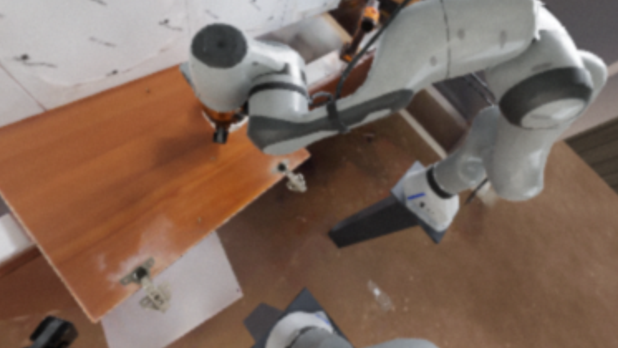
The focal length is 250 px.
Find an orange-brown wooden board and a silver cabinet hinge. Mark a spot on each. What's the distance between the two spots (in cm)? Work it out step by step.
Orange-brown wooden board: pixel (156, 183), depth ~ 61.5 cm
Silver cabinet hinge: pixel (143, 277), depth ~ 53.0 cm
Gap across the image ~ 18.9 cm
Depth gap = 61.5 - 53.0 = 8.5 cm
Straight-line distance = sqrt(gap across the image**2 + depth gap**2) = sqrt(18.9**2 + 8.5**2) = 20.7 cm
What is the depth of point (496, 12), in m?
0.293
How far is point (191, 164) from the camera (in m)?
0.663
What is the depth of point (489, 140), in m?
0.632
